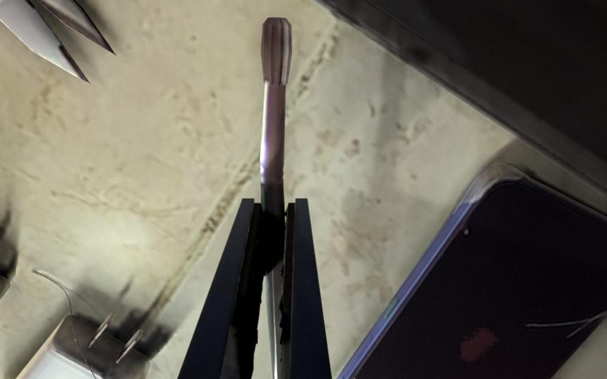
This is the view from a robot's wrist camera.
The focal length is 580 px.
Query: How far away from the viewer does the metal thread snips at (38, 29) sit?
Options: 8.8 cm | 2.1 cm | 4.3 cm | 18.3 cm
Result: 18.3 cm
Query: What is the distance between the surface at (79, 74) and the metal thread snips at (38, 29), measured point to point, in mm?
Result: 18 mm
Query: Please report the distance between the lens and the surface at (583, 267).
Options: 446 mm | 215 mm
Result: 215 mm
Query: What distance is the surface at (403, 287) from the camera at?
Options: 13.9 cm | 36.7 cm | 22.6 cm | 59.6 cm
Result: 22.6 cm
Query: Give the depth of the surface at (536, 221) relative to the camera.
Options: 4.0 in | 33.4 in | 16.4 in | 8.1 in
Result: 8.1 in
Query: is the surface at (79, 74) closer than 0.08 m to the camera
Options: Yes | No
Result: No
